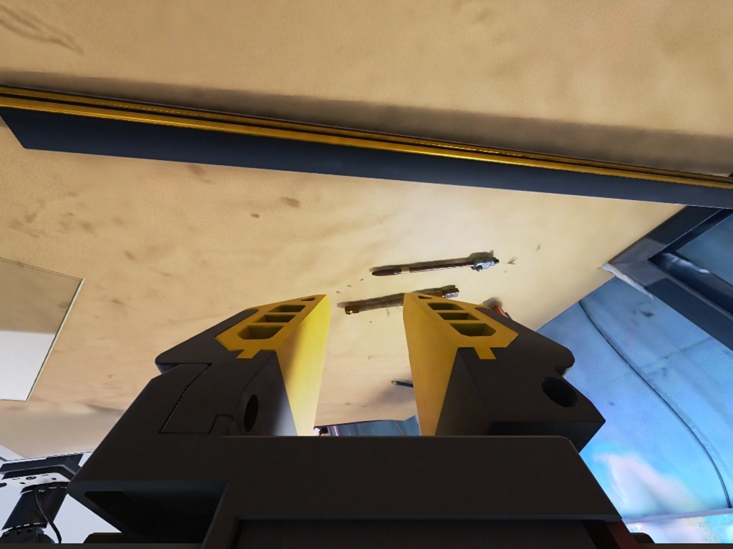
Q1. what depth is the thin rod at (395, 303) at
A rough figure will do.
A1. 0.30 m

Q2. How far does the camera sit from the wire at (713, 463)? A rough figure will do.
A2. 0.30 m

Q3. How long would a straight line from the wire at (713, 463) to point (178, 129) be? A rough figure will do.
A3. 0.63 m

Q4. Let me know the depth of point (399, 527). A rough figure will do.
A4. 0.03 m

Q5. Which has more distance from the camera: point (7, 523) or point (484, 470)?
A5. Point (7, 523)

